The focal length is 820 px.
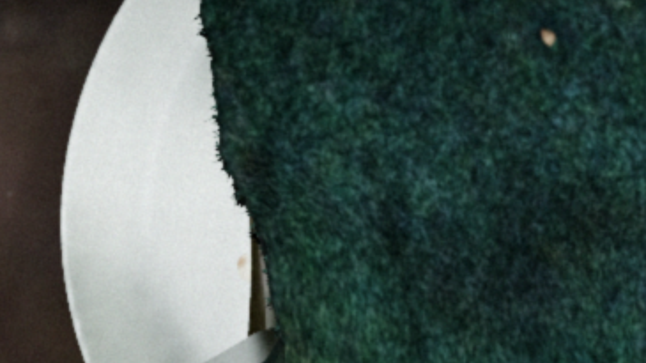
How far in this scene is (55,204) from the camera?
20.1cm

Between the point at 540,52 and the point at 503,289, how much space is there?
0.075ft

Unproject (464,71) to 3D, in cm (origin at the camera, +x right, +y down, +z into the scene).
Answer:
(1.4, -1.1, 7.8)

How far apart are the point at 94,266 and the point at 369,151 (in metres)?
0.110

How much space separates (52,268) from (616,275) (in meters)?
0.152

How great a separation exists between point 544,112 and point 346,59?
20 millimetres

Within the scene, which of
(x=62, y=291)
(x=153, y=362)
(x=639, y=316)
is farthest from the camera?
(x=62, y=291)

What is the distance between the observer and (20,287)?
197 mm

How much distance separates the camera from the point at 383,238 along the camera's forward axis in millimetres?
78

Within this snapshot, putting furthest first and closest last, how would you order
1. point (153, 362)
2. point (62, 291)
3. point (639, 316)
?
point (62, 291) → point (153, 362) → point (639, 316)

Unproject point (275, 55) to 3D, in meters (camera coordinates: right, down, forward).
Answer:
(-0.005, -0.012, 0.080)

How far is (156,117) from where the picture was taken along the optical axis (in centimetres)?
19.6

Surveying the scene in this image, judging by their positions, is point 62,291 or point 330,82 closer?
point 330,82

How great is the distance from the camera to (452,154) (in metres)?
0.078

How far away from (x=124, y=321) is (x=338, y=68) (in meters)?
0.110

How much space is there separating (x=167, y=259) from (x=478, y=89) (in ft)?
0.396

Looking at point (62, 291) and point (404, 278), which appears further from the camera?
point (62, 291)

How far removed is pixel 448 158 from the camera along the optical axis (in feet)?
0.255

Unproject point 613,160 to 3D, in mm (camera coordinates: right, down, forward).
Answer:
(28, -2, 78)

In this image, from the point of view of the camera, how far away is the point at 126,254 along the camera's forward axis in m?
0.181

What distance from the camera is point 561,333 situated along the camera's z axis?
7.4cm

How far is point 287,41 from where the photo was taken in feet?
0.260
